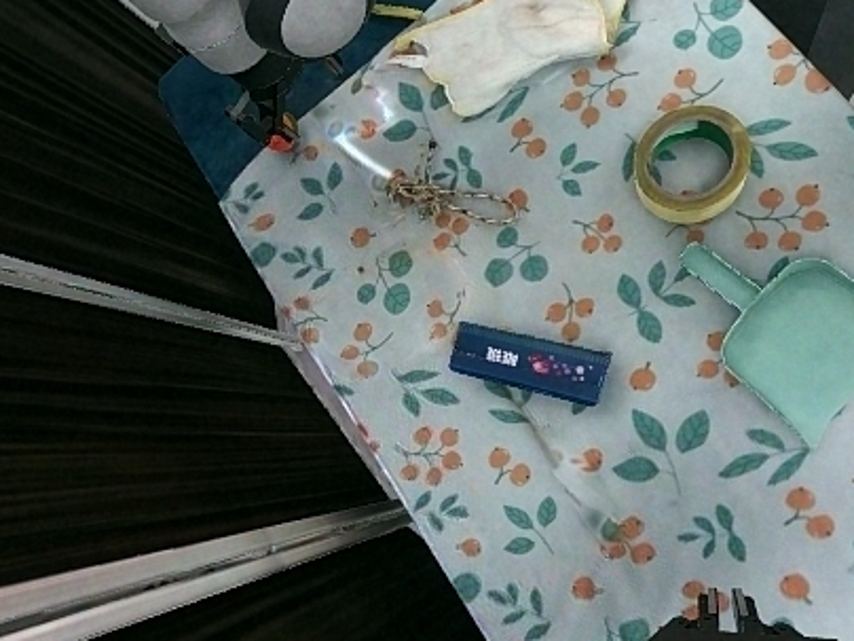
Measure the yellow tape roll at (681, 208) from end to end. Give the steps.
Real span ≈ 10.9 cm
Edge pixels: (692, 106), (692, 221)
Span in the image = 221 - 106 = 115 px
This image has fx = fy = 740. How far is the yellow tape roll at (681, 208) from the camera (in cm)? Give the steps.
Depth = focal length · real span / span in the image = 740 · 10.9 / 115 = 70.1 cm
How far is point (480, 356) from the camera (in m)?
0.797
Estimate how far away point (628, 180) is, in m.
0.780
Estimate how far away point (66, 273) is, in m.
1.055
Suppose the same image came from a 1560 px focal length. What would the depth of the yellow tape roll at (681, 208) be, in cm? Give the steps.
Depth = focal length · real span / span in the image = 1560 · 10.9 / 115 = 147.9 cm
